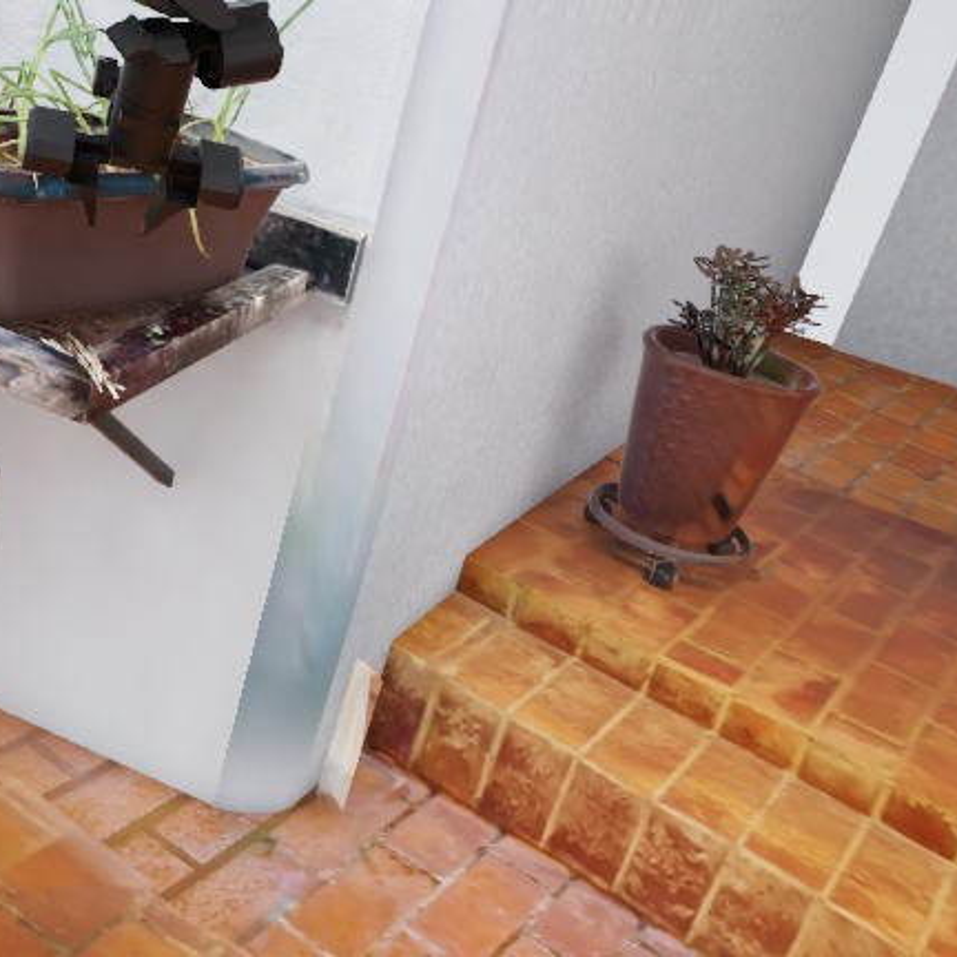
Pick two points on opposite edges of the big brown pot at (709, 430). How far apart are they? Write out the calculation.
True span ≈ 29.4 cm
Opposite edges: (635, 386), (781, 452)
Span in the image = sqrt((781 - 635)^2 + (452 - 386)^2) = 160 px
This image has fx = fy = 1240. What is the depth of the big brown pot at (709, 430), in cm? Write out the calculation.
Depth = focal length * true span / span in the image = 1240 * 29.4 / 160 = 227.8 cm
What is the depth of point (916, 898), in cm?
182.6
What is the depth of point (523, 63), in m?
1.62
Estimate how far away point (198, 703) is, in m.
1.97
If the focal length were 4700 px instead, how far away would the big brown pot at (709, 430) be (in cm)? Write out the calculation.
Depth = focal length * true span / span in the image = 4700 * 29.4 / 160 = 863.6 cm
